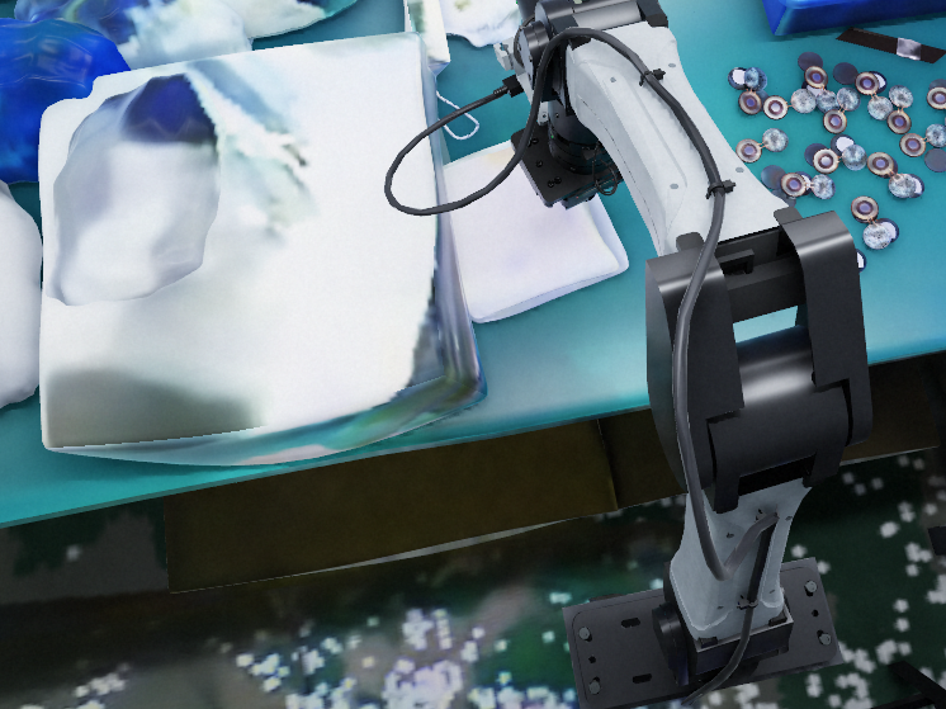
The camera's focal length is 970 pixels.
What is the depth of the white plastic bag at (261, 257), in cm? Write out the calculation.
True size: about 32.8 cm
Edges: (43, 288), (453, 230)
Size in the image = sqrt((453 - 43)^2 + (288 - 230)^2) = 414 px
Depth = focal length * true size / size in the image = 970 * 32.8 / 414 = 76.9 cm
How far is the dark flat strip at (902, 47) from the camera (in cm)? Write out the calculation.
True size: about 9.8 cm
Edges: (843, 32), (940, 57)
Size in the image = sqrt((940 - 843)^2 + (57 - 32)^2) = 100 px
Depth = focal length * true size / size in the image = 970 * 9.8 / 100 = 95.1 cm
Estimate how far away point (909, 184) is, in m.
0.901
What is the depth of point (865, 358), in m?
0.442
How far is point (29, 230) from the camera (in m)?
0.848
